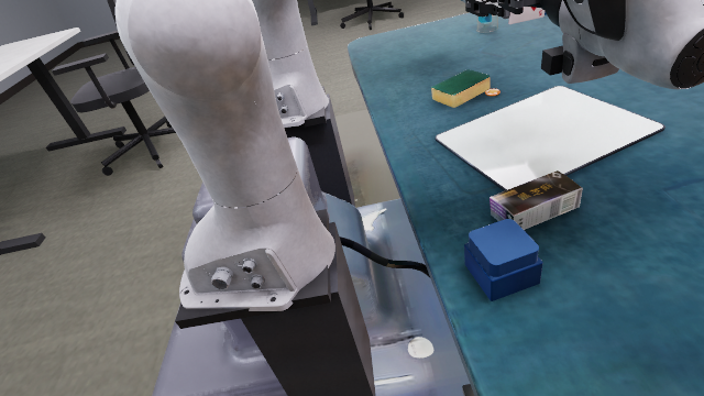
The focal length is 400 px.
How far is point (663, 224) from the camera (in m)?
0.51
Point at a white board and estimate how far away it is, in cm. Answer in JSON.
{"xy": [526, 127], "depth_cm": 73.1}
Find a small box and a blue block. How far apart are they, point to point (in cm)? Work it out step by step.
Small box: pixel (560, 197), depth ~ 53.4 cm
Blue block: pixel (497, 249), depth ~ 45.6 cm
Offset across the image ~ 12.5 cm
Depth offset = 53.4 - 45.6 = 7.8 cm
Total distance = sqrt(offset across the image**2 + depth offset**2) = sqrt(12.5**2 + 7.8**2) = 14.7 cm
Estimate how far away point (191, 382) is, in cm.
86.8
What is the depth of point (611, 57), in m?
0.41
